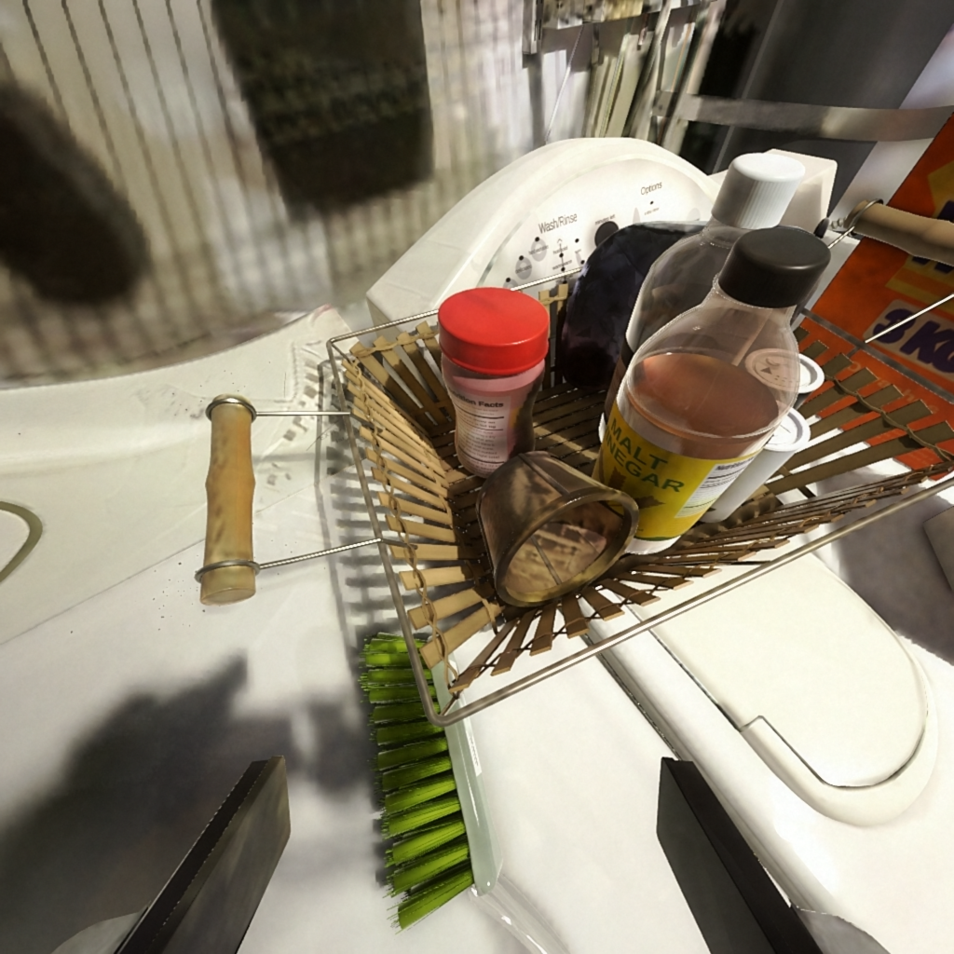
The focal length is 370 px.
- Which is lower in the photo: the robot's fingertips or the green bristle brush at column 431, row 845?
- the green bristle brush at column 431, row 845
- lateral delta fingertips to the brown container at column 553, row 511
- 0.039 m to the right
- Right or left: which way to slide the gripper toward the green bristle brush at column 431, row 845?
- left
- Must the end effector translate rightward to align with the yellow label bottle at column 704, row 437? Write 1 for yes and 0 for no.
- 1
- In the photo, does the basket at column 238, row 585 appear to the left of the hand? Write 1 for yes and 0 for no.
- 1
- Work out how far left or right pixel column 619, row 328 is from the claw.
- 0.124 m to the right
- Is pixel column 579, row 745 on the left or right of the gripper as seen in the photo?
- right
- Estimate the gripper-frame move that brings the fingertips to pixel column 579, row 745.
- 0.062 m to the right, 0.104 m down, 0.112 m forward
